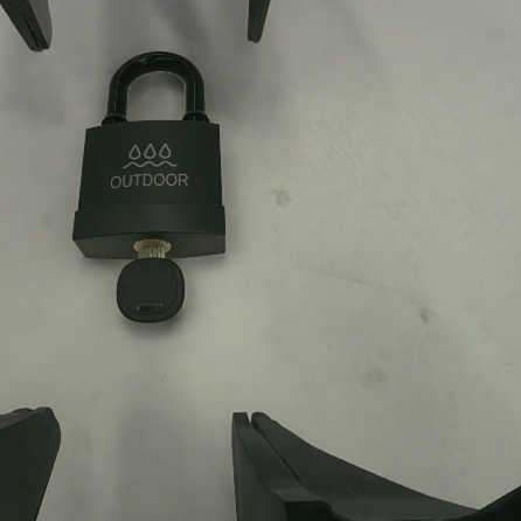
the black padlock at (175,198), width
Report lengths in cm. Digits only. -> 5.4
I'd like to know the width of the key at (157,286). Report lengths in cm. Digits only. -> 2.4
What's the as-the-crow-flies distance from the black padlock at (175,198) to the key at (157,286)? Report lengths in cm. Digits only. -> 3.3
